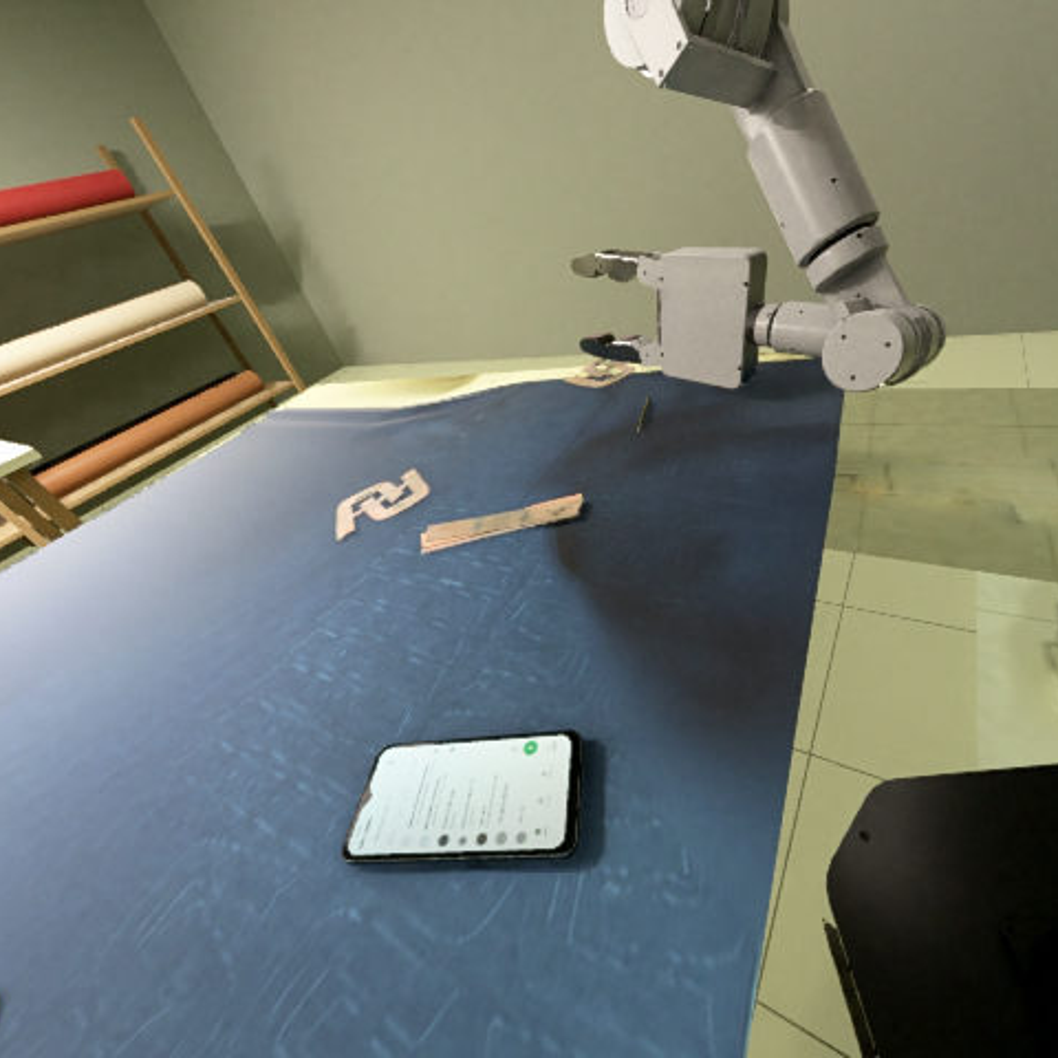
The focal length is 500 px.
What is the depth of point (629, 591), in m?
0.448
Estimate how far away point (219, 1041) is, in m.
0.268
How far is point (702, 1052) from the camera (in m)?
0.221
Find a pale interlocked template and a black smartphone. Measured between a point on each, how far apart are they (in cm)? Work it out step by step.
Pale interlocked template: at (393, 494), depth: about 70.3 cm
Black smartphone: at (541, 792), depth: about 31.8 cm
Offset across the image: about 31.9 cm
Depth offset = 70.3 - 31.8 = 38.5 cm
Total distance = sqrt(offset across the image^2 + depth offset^2) = sqrt(31.9^2 + 38.5^2) = 50.0 cm
